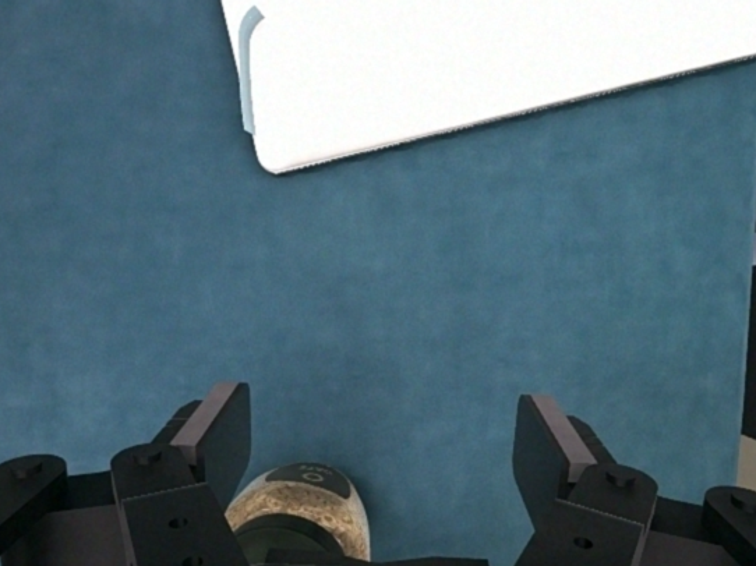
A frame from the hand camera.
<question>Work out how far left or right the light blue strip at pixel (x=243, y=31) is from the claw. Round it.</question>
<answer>Estimate: 0.08 m to the left.</answer>
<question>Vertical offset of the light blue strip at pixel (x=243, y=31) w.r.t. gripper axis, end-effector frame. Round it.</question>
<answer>Offset is 0.13 m up.</answer>
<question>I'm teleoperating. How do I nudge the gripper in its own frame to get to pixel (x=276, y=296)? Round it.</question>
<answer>The gripper should go 0.07 m to the left, 0.02 m down and 0.22 m forward.</answer>
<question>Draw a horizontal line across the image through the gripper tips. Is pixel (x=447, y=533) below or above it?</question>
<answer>In the image, pixel (x=447, y=533) is below the gripper tips.</answer>
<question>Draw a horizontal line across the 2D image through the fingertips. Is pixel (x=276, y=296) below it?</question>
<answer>No.</answer>
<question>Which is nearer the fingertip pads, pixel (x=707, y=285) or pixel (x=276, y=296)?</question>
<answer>That would be pixel (x=276, y=296).</answer>
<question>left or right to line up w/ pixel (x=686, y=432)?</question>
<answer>Confirmed: right.</answer>
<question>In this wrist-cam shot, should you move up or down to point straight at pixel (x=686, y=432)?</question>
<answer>Nudge it down.</answer>
